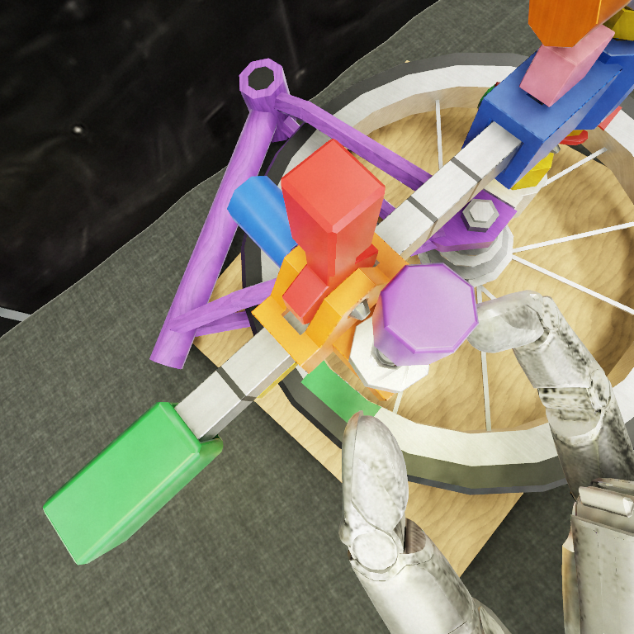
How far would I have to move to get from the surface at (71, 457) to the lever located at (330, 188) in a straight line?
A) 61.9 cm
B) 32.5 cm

B

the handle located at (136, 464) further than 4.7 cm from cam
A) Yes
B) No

A

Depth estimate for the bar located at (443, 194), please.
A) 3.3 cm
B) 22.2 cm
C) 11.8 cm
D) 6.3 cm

C

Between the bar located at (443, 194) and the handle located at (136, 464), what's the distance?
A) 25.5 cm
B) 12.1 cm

B

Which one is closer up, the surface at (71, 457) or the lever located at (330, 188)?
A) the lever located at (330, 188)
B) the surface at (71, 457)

A

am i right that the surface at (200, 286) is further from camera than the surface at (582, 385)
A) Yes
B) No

A

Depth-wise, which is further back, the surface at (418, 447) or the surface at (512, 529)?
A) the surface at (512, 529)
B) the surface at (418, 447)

A

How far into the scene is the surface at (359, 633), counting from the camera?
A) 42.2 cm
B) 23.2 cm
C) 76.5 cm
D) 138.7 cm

B

